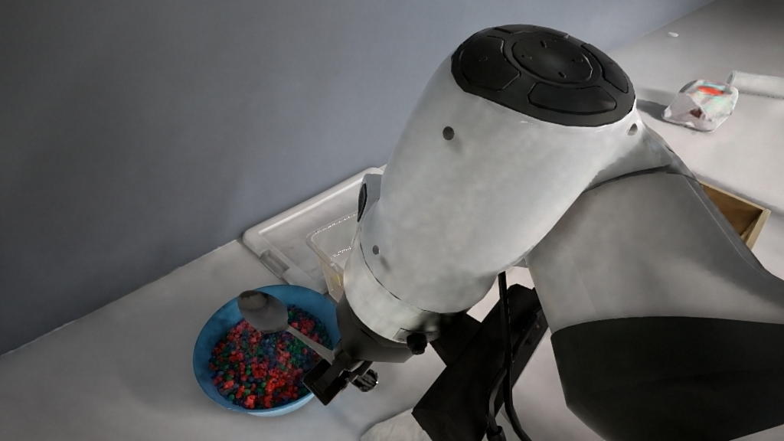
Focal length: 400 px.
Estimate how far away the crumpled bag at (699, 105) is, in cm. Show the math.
Real size ≈ 14.3 cm
Endpoints: (693, 127), (707, 80)
Size in pixels = √((707 − 693)² + (127 − 80)²) = 49 px
Distance from the camera = focal length × real size ÷ size in pixels = 400 × 14.3 ÷ 49 = 116.7 cm
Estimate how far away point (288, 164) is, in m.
0.719
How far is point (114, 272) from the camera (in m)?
0.575
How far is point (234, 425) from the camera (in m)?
0.467
